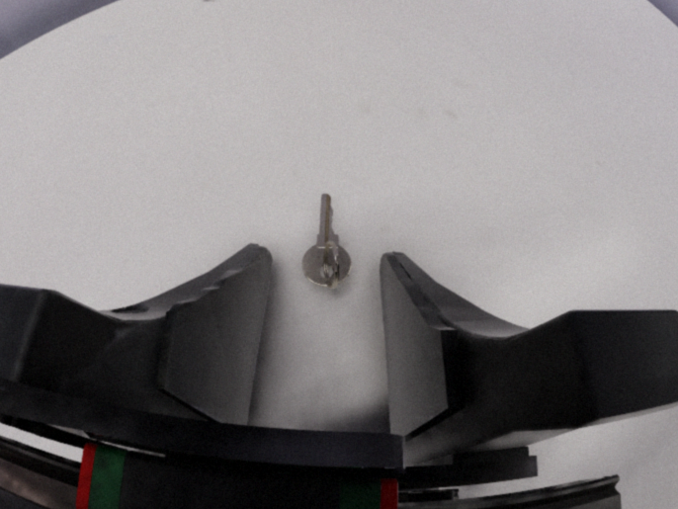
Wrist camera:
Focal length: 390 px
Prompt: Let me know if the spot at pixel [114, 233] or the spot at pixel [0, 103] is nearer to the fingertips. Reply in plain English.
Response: Go with the spot at pixel [114, 233].

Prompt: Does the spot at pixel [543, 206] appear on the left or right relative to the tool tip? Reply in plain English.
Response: That's right.

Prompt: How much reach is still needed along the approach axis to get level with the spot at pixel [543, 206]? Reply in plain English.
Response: Still 0.036 m.

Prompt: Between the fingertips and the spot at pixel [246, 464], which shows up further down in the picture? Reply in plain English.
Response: In the picture, the spot at pixel [246, 464] appears further down.

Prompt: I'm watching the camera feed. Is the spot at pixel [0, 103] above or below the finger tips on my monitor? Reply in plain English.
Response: The spot at pixel [0, 103] appears above the finger tips in the frame.

